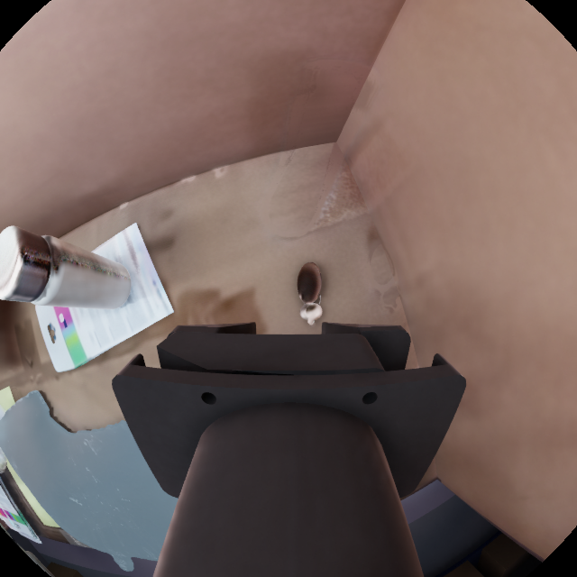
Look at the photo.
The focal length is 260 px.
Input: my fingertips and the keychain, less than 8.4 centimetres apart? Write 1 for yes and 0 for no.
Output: 0
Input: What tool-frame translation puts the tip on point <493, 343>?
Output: Right 19.1 centimetres / down 2.7 centimetres / forward 1.2 centimetres.
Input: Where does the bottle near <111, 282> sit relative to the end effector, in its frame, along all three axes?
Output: Left 20.2 centimetres / up 1.2 centimetres / forward 8.8 centimetres.
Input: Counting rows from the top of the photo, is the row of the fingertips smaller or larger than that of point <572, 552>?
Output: Smaller.
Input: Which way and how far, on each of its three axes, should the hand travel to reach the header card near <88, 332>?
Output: Left 28.4 centimetres / down 6.5 centimetres / forward 10.9 centimetres.
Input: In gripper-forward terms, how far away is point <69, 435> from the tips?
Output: 3.1 centimetres.
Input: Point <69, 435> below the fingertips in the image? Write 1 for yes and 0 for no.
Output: 1.
